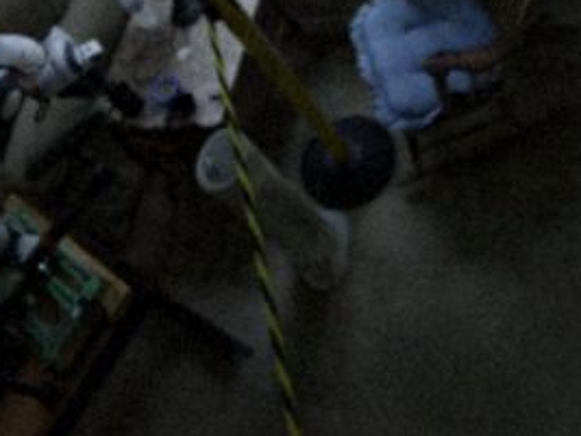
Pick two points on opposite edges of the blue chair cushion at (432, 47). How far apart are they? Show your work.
True size ≈ 42.4 cm
Opposite edges: (361, 75), (493, 24)
Size in pixels = √((493 − 361)² + (75 − 24)²) = 142 px
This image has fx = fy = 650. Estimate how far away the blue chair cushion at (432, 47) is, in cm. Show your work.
Distance from the camera = focal length × true size ÷ size in pixels = 650 × 42.4 ÷ 142 = 194.1 cm
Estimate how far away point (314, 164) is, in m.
2.31
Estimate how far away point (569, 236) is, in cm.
181.5
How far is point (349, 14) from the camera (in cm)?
248.5
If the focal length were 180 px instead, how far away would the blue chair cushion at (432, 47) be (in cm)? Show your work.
Distance from the camera = focal length × true size ÷ size in pixels = 180 × 42.4 ÷ 142 = 53.7 cm
